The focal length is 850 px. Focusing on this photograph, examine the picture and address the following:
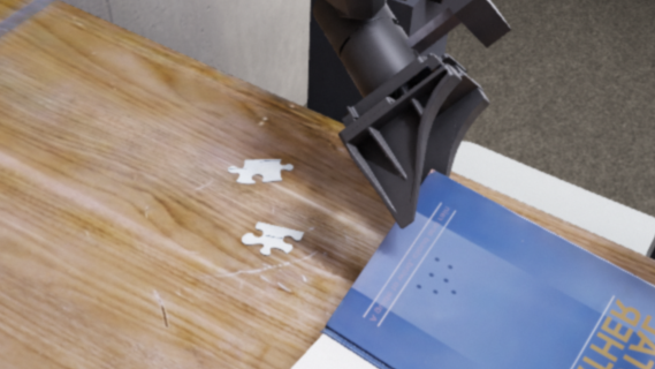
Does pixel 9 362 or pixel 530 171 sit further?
pixel 530 171

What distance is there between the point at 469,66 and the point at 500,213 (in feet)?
5.674

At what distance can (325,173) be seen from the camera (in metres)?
0.797

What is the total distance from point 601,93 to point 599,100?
32mm

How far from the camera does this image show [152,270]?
2.326ft

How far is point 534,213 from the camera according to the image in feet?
2.530

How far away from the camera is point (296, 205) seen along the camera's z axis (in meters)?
0.766

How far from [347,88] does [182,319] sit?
538 millimetres

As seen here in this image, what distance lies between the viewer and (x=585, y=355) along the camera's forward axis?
1.974 ft

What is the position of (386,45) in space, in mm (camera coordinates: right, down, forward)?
(46, -110, 670)

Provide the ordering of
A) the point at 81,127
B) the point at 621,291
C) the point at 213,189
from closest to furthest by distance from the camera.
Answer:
the point at 621,291
the point at 213,189
the point at 81,127

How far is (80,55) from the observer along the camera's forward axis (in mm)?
904

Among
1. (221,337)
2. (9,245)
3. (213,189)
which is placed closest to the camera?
(221,337)

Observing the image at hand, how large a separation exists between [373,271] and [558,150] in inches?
61.38

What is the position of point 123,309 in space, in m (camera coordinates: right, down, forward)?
(-0.163, 0.100, 0.681)

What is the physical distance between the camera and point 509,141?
212.9cm

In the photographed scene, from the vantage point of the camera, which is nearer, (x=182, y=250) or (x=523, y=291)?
(x=523, y=291)

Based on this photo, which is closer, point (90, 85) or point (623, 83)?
point (90, 85)

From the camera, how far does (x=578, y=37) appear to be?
245.4cm

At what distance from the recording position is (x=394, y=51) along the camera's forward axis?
66.8cm

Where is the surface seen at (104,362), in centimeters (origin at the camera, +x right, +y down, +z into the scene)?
(-17.0, 13.5, 64.6)

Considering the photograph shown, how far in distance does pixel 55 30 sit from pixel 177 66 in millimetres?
149

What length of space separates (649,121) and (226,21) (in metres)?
1.168
